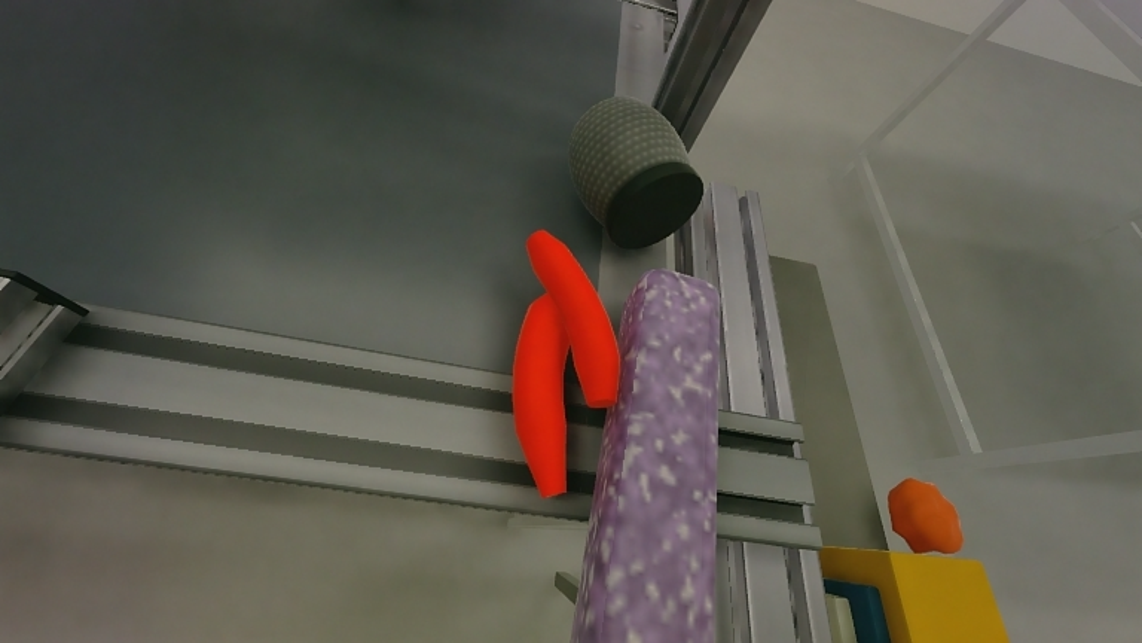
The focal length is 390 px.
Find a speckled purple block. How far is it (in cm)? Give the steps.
Pixel: (656, 421)
Opposite edges: (599, 455), (716, 457)
Span in the image = √((716 − 599)² + (457 − 455)²) = 117 px
Real span ≈ 4.6 cm
Depth = focal length × real span / span in the image = 390 × 4.6 / 117 = 15.3 cm
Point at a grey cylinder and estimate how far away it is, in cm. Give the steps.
Pixel: (610, 145)
Opposite edges: (595, 104), (667, 238)
Span in the image = √((667 − 595)² + (238 − 104)²) = 152 px
Real span ≈ 8.3 cm
Depth = focal length × real span / span in the image = 390 × 8.3 / 152 = 21.3 cm
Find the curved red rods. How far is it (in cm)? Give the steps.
Pixel: (544, 357)
Opposite edges: (514, 361), (619, 372)
Span in the image = √((619 − 514)² + (372 − 361)²) = 106 px
Real span ≈ 4.7 cm
Depth = focal length × real span / span in the image = 390 × 4.7 / 106 = 17.3 cm
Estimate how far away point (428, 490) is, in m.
0.160
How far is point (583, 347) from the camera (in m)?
0.164
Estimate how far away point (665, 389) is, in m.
0.156
